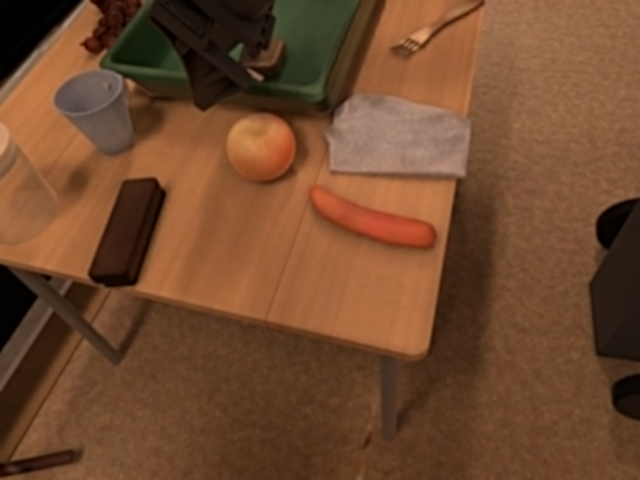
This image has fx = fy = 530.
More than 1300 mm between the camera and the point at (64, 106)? no
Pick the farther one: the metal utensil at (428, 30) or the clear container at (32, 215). The farther one is the metal utensil.
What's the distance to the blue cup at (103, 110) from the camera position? It's about 547 mm away.
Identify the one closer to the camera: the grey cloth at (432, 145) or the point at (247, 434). I'd say the grey cloth at (432, 145).
